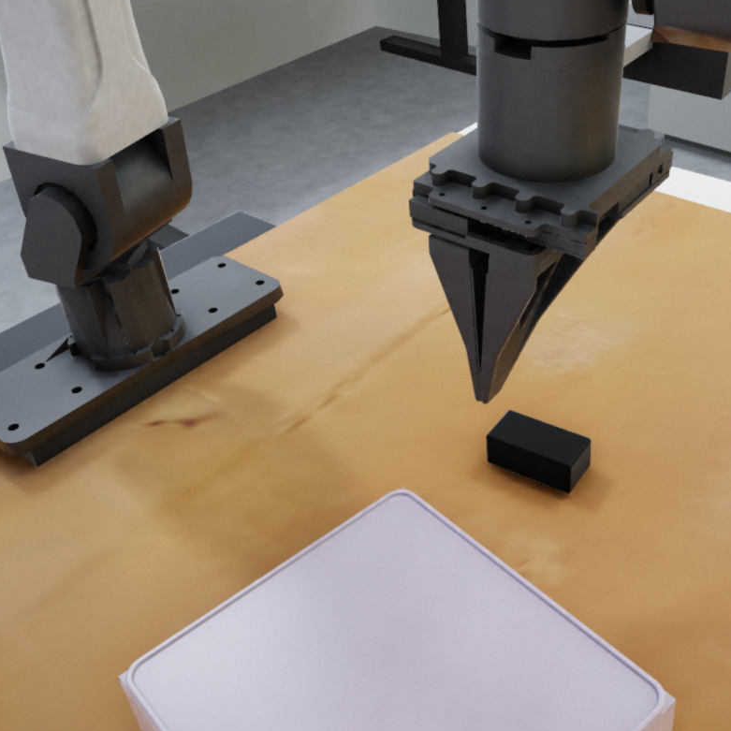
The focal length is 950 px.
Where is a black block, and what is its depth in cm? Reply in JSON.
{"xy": [552, 460], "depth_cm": 48.5}
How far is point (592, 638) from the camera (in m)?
0.36
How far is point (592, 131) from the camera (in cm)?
36.0
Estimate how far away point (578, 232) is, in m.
0.35
